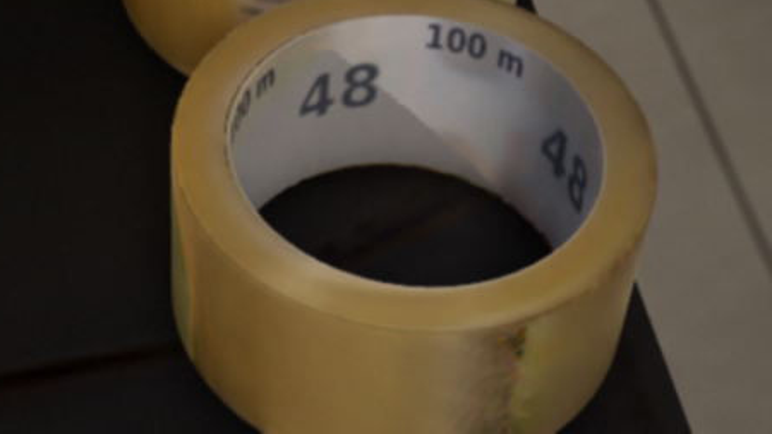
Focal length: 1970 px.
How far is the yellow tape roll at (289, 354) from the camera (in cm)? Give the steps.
True span ~ 9.9 cm
Edges: (171, 208), (653, 208)
Span in pixels = 653 - 171 = 482 px
Distance from the camera = focal length * true span / span in pixels = 1970 * 9.9 / 482 = 40.5 cm
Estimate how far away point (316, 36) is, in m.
0.44
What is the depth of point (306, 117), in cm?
46.0
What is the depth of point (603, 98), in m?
0.43
